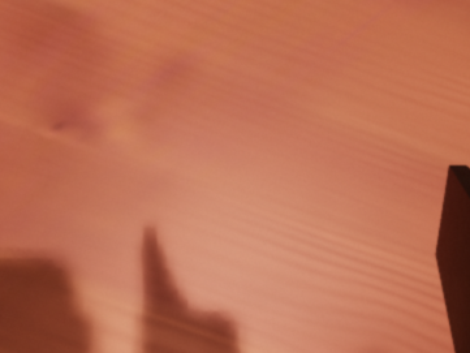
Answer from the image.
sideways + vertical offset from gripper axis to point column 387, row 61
Move 7.7 cm to the right and 11.7 cm down.
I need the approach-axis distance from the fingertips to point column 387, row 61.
It's 25.2 cm.
